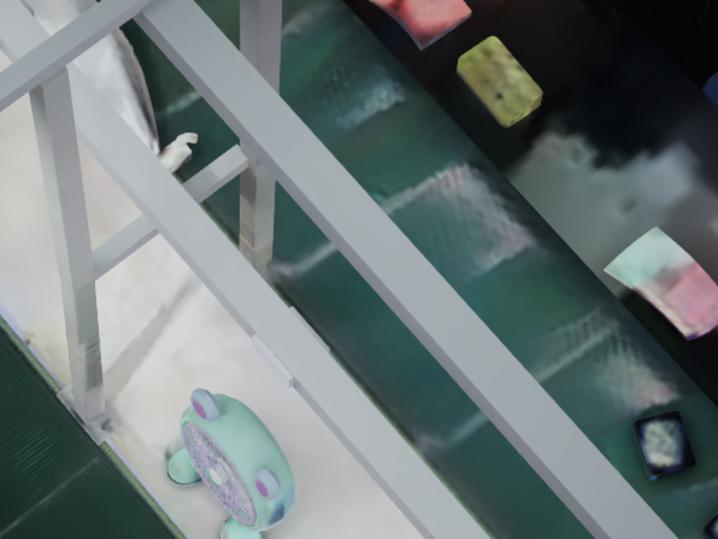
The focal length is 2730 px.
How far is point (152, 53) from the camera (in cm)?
481.2
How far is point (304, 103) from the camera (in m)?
4.78
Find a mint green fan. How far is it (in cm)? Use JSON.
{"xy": [210, 441], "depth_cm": 439.4}
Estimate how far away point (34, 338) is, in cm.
460.4
